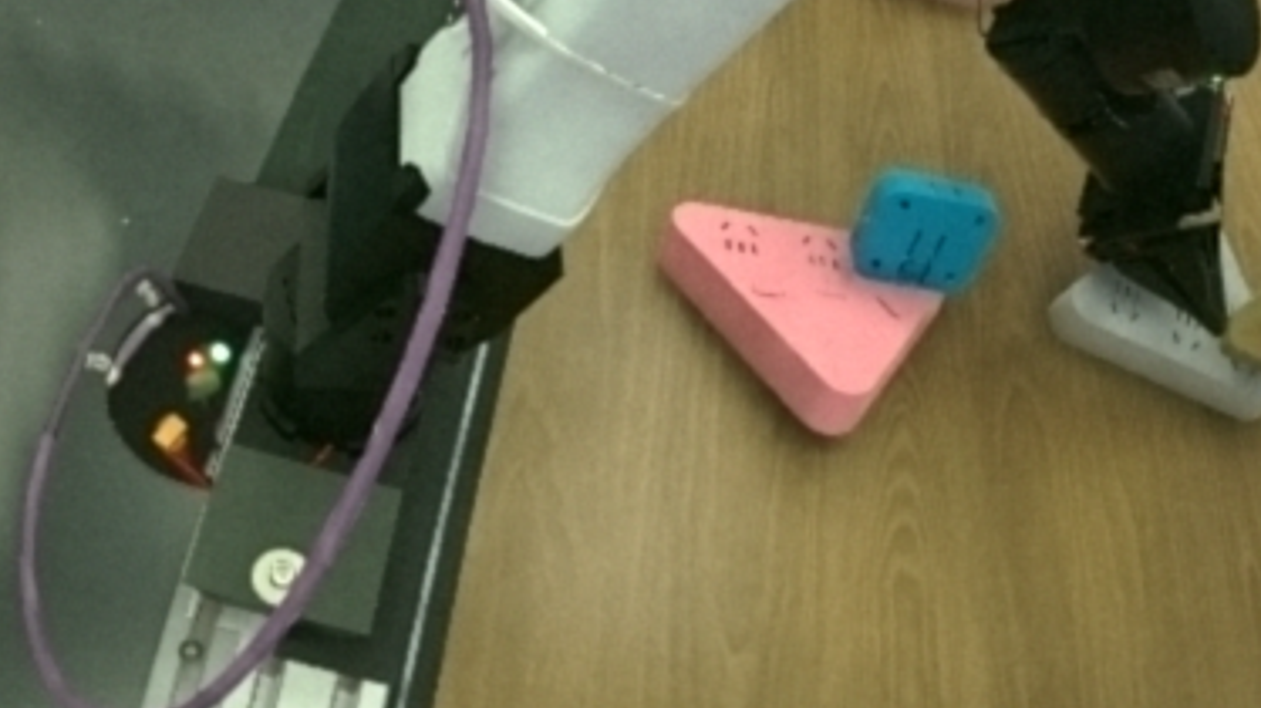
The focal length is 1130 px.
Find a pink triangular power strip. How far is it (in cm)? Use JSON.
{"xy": [834, 345], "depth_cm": 50.2}
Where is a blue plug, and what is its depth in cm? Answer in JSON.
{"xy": [942, 237], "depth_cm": 53.6}
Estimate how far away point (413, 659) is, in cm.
41.0
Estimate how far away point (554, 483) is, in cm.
46.8
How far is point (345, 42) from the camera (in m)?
0.58
